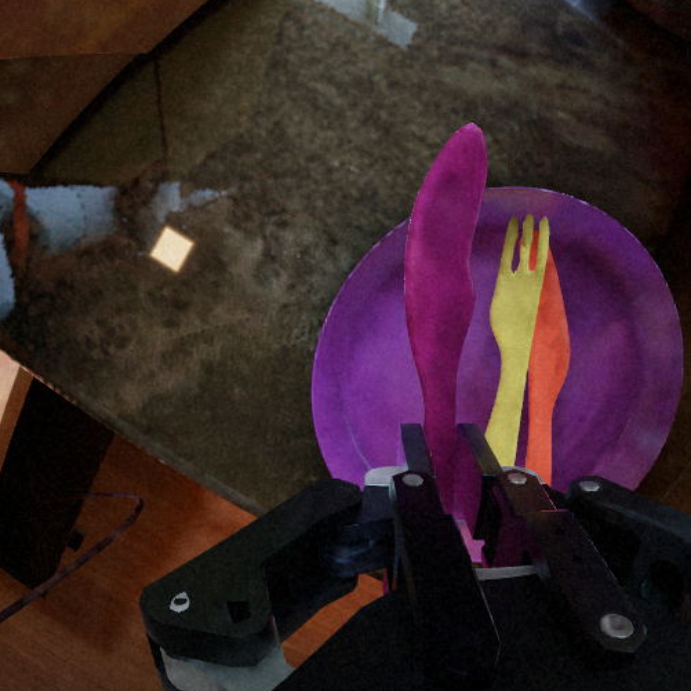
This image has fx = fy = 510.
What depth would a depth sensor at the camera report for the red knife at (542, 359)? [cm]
22.7 centimetres.
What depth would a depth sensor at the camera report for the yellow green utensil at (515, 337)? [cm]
22.7 centimetres.
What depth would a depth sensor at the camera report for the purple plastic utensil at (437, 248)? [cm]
14.3 centimetres.
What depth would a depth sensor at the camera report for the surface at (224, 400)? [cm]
25.0 centimetres.
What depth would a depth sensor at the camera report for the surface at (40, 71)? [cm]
16.1 centimetres.
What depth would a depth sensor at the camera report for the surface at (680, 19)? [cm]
17.7 centimetres.
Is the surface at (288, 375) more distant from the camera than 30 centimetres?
No.
